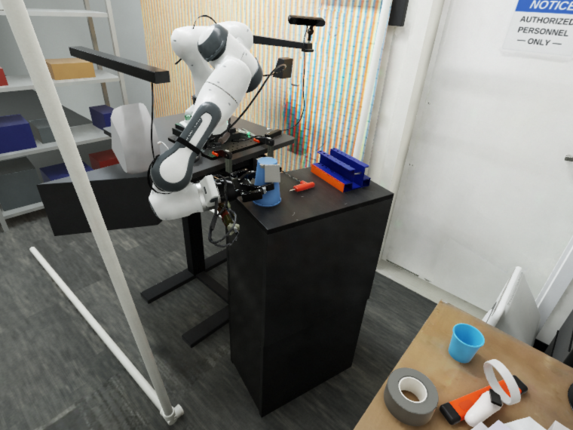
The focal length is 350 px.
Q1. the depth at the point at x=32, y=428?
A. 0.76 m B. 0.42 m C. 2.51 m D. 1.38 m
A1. D

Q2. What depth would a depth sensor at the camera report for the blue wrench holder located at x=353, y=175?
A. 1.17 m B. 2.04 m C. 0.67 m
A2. A

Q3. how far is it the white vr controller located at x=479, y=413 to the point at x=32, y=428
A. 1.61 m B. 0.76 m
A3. A

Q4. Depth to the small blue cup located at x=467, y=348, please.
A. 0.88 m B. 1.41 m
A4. A

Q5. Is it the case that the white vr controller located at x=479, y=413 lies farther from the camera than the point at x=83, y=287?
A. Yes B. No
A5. B

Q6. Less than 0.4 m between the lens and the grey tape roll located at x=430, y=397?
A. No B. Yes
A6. A

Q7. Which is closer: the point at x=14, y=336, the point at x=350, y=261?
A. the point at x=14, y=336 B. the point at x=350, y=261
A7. B

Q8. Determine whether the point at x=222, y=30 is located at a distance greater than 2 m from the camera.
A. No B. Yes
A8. A

